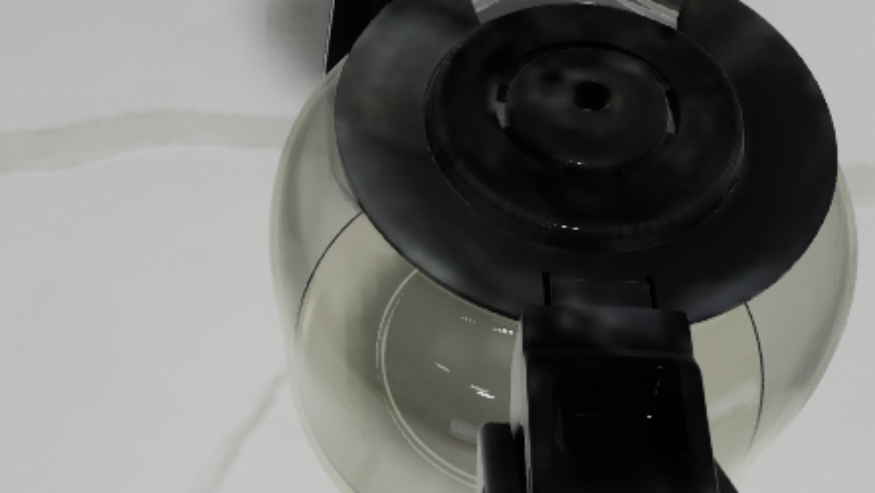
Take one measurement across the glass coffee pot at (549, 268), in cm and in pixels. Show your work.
True size ≈ 10.8 cm
Opposite edges: (269, 209), (815, 388)
Size in the image = √((815 - 269)² + (388 - 209)²) = 575 px
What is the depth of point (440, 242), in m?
0.164
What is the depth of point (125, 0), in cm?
40.4
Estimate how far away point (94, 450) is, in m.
0.298
